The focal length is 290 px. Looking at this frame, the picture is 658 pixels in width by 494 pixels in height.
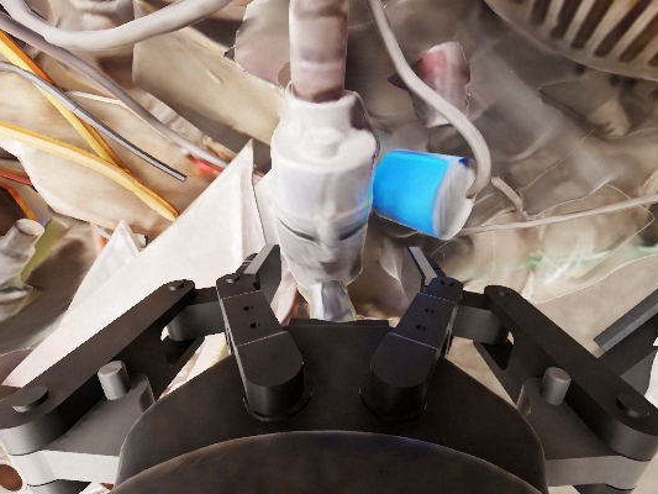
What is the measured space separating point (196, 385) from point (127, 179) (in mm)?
175

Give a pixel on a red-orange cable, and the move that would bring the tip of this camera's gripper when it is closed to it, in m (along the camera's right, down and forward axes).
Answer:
(11,173), offset (-0.243, -0.063, 0.077)

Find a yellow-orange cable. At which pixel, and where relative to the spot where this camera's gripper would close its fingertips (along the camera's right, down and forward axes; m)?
(116, 172), offset (-0.139, -0.055, 0.034)

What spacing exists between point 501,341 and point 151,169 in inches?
9.69

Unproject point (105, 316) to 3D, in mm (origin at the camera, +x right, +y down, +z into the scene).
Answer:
(-175, 55, 240)

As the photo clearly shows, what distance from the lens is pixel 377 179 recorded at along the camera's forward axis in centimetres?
19.8

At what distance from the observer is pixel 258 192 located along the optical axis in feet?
0.698

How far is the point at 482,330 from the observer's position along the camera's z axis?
0.337 ft

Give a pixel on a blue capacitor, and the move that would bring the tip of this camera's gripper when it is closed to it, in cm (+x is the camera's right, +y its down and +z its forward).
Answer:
[428,206], offset (5.2, -3.2, 1.1)

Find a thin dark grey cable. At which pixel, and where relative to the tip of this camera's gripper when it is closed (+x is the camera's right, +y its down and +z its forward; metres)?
(87, 116), offset (-0.146, -0.083, 0.021)

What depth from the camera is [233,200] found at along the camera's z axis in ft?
0.676

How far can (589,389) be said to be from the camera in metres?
0.061

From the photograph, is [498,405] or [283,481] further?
[498,405]

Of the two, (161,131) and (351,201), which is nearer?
(351,201)

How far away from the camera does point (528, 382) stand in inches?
2.86

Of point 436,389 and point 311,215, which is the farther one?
point 311,215

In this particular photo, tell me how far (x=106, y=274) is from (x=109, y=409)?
20.5 cm

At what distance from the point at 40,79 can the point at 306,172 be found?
0.512 feet

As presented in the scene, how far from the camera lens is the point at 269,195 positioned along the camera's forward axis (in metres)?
0.214

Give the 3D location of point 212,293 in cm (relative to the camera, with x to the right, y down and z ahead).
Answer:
(-4.3, 1.8, 11.3)

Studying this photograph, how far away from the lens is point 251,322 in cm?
7.9
